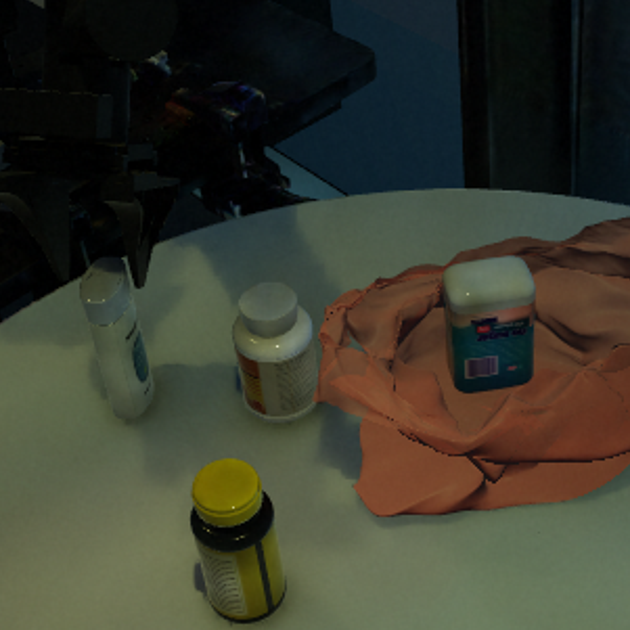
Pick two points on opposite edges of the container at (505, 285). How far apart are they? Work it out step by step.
True span: about 6.0 cm
Opposite edges: (446, 326), (533, 322)
Apparent span = sqrt((533 - 446)^2 + (326 - 322)^2) = 87 px
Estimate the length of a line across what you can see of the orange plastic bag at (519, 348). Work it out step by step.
True span: about 18.3 cm
Opposite edges: (497, 243), (551, 502)
Apparent span = sqrt((551 - 497)^2 + (502 - 243)^2) = 265 px
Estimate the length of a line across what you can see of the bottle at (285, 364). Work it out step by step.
True span: about 5.4 cm
Opposite edges: (238, 371), (315, 360)
Apparent span = sqrt((315 - 238)^2 + (371 - 360)^2) = 78 px
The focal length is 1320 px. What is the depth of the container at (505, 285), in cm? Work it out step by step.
Depth = focal length * true span / apparent span = 1320 * 6.0 / 87 = 91.0 cm
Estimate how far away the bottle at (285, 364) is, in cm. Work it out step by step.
Depth = focal length * true span / apparent span = 1320 * 5.4 / 78 = 91.4 cm
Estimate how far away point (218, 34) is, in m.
1.420
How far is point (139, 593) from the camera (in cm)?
84.6
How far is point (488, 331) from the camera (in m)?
0.906
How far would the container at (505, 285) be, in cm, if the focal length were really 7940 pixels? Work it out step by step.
Depth = focal length * true span / apparent span = 7940 * 6.0 / 87 = 547.6 cm
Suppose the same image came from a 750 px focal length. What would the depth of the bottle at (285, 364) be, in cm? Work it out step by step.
Depth = focal length * true span / apparent span = 750 * 5.4 / 78 = 51.9 cm
